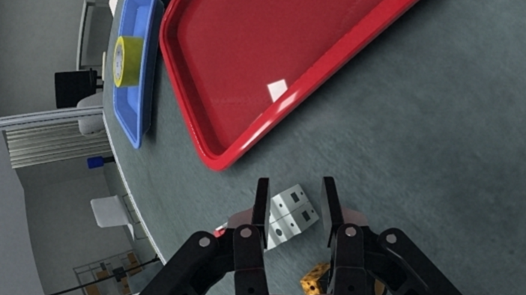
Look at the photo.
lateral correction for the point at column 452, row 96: Right
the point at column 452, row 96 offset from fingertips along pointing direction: 1.5 cm
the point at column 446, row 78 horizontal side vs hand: Right
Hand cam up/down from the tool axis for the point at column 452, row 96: Up
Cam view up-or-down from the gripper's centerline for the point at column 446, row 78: Up
